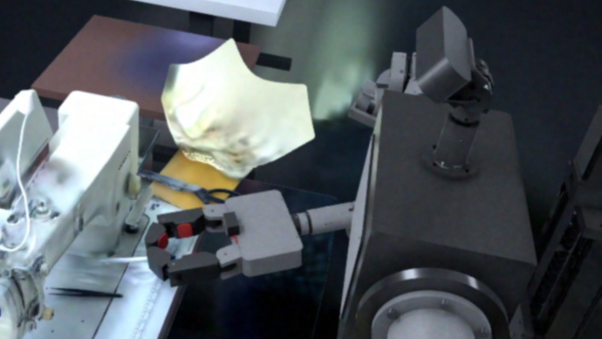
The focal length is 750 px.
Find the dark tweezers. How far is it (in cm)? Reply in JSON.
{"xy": [84, 292], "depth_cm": 134.2}
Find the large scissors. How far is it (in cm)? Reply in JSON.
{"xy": [197, 190], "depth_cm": 160.1}
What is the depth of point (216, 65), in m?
1.930
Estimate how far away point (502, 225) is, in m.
0.844
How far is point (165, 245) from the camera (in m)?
1.407
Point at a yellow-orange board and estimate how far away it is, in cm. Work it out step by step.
Location: (207, 176)
Edges: (167, 162), (241, 182)
Size in pixels = √((241 − 167)² + (182 − 162)²) = 77 px
Physical size ≈ 17.3 cm
Depth = focal length × physical size / size in pixels = 750 × 17.3 / 77 = 168.5 cm
